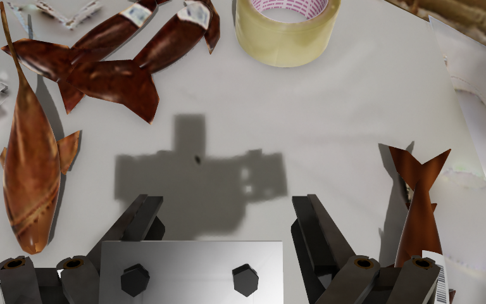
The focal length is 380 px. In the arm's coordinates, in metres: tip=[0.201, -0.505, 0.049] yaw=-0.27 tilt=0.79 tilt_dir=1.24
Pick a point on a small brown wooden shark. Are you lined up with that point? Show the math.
Small brown wooden shark: pixel (37, 156)
Where the gripper would land if lowered straight down: (224, 259)
Offset right in the image: about -0.145 m
Offset up in the image: about 0.068 m
Image right, in the arm's axes = (cos(yaw), sin(yaw)) = (cos(-0.27), sin(-0.27)) = (0.964, -0.267)
Image up, in the arm's axes = (-sin(yaw), cos(yaw)) = (0.267, 0.964)
Move = offset right * image right + offset up * image up = -0.145 * (0.964, -0.267) + 0.068 * (0.267, 0.964) = (-0.122, 0.104) m
Target = tip + move = (0.201, -0.505) + (-0.122, 0.104) = (0.079, -0.401) m
Length of the move = sqrt((-0.122)^2 + 0.104^2) = 0.160 m
Lined up (within 0.02 m)? 0.160 >= 0.02, so no
